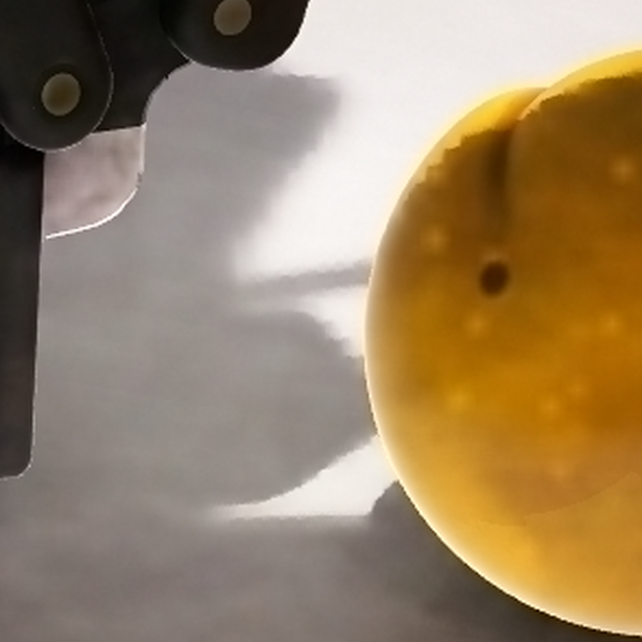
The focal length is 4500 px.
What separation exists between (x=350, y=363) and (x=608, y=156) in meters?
0.088

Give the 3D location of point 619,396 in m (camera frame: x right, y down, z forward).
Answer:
(0.029, 0.007, 0.433)

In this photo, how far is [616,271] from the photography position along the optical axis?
1.423 ft

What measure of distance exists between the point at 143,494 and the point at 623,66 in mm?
77

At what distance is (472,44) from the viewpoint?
0.610m

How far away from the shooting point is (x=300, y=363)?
0.521 meters

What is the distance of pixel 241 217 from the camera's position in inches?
21.88

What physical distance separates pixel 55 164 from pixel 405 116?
0.140 meters

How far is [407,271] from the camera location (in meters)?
0.450

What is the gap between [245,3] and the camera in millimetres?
446

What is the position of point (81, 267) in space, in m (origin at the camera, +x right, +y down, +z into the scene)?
(-0.029, -0.006, 0.540)

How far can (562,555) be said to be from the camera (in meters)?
0.443

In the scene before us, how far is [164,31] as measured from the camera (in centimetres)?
44.8

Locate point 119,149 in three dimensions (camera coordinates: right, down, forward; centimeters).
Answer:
(-2.0, -1.7, 45.4)

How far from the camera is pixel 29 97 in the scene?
440mm
